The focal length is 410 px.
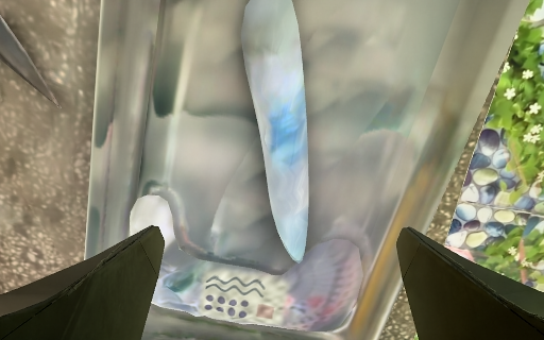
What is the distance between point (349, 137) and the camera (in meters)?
0.244

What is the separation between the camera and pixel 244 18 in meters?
0.216

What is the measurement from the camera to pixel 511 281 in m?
0.095

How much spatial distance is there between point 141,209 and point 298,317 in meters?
0.128

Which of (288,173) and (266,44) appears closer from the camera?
(266,44)

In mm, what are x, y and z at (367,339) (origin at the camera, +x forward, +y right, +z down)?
(282, 65, 116)

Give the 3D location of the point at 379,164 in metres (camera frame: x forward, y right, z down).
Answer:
(0.250, 0.066, -0.004)

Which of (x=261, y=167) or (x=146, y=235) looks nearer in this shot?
(x=146, y=235)

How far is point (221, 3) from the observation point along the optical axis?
0.714 feet

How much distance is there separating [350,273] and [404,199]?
6.2 centimetres

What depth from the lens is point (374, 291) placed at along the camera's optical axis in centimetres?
27.4

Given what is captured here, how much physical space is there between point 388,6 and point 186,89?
0.390 ft

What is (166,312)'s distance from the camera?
29.6cm

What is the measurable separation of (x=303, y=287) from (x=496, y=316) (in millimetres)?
198

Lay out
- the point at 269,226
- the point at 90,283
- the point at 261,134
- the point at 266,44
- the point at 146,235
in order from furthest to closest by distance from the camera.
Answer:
1. the point at 269,226
2. the point at 261,134
3. the point at 266,44
4. the point at 146,235
5. the point at 90,283

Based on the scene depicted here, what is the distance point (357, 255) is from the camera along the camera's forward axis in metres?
0.270

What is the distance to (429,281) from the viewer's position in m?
0.121
